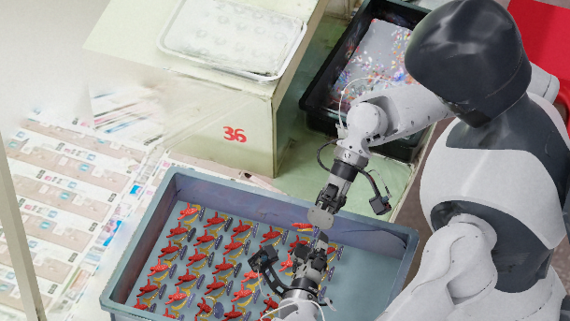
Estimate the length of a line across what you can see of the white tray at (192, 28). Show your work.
Physical span ≈ 31.2 cm
Edges: (167, 18), (294, 53)
Span in pixels = sqrt((294 - 167)^2 + (53 - 18)^2) = 132 px
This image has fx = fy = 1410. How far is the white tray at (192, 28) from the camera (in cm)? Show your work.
Distance from the camera = focal length * physical span / span in pixels = 1410 * 31.2 / 132 = 333.3 cm
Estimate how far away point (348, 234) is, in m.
3.226
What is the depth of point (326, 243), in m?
2.915
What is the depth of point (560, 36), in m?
4.117
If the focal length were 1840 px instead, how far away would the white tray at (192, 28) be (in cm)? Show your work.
Distance from the camera = focal length * physical span / span in pixels = 1840 * 31.2 / 132 = 434.9 cm
